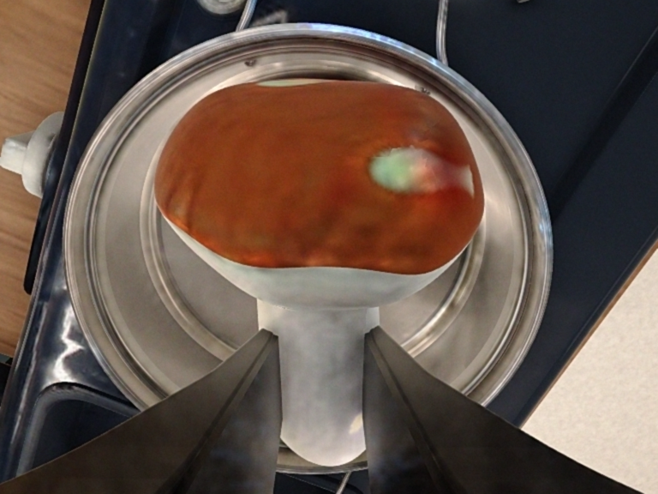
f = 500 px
Operator: What distance separates the surface at column 643, row 402 from the camera?
Robot: roughly 103.1 cm
Operator: Depth reading at the surface at column 364, row 87?
Robot: roughly 7.6 cm
Operator: Determine whether the surface at column 94, row 186 is positioned at a distance of less than 20 cm from the camera. Yes or no?
Robot: yes
Operator: Now determine: the surface at column 73, row 379 or the surface at column 301, row 376, which is farther from the camera?
Robot: the surface at column 73, row 379
Operator: Let me check the distance from the surface at column 78, row 182 to the surface at column 301, row 376.
Robot: roughly 5.6 cm
Operator: How far from the camera would you say the surface at column 446, row 416 is?
Robot: roughly 5.5 cm
